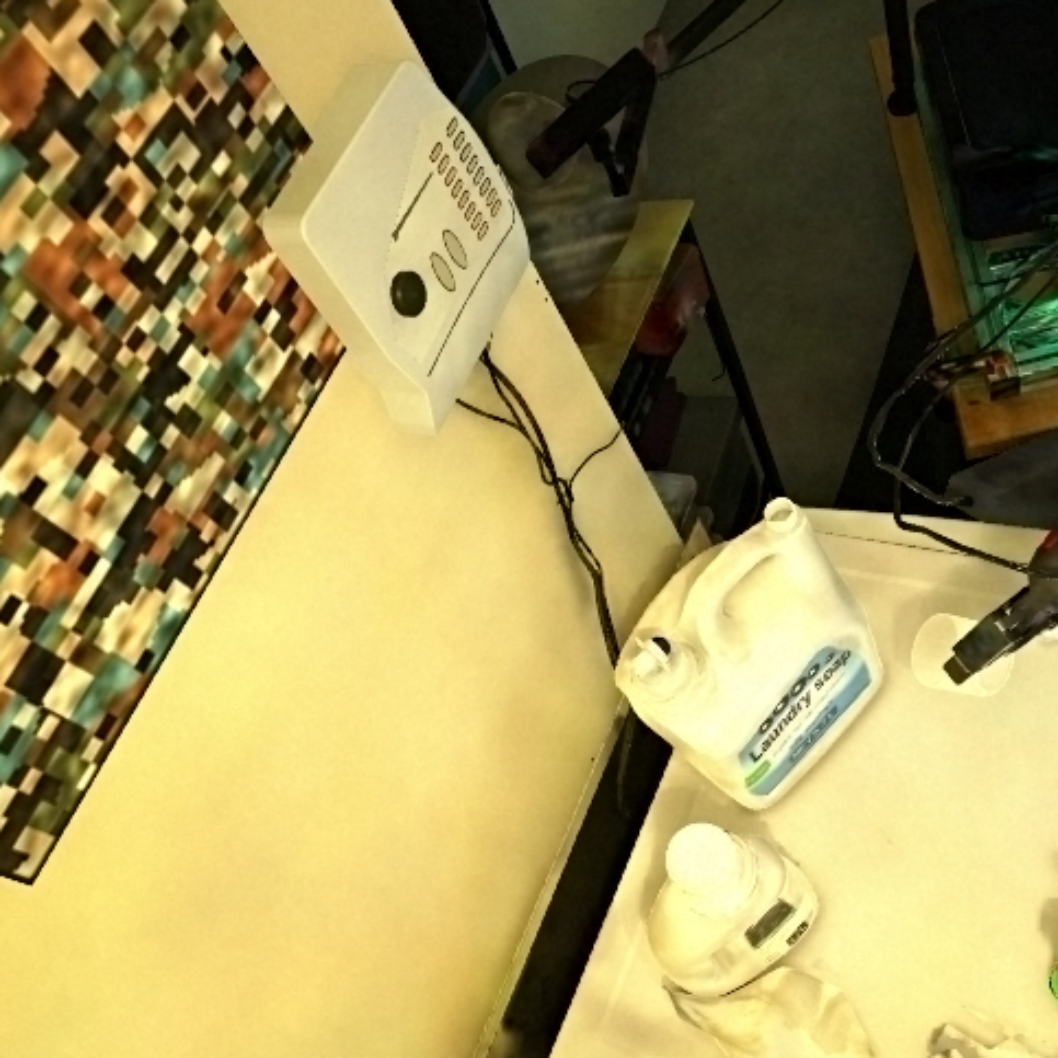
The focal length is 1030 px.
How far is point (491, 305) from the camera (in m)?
0.795
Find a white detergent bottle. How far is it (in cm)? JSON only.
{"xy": [780, 905], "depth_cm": 88.7}
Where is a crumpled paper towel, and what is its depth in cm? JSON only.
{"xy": [780, 1050], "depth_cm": 92.6}
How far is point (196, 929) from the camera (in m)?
0.718
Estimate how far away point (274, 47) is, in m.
0.637
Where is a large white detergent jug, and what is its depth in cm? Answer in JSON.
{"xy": [715, 658], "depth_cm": 90.6}
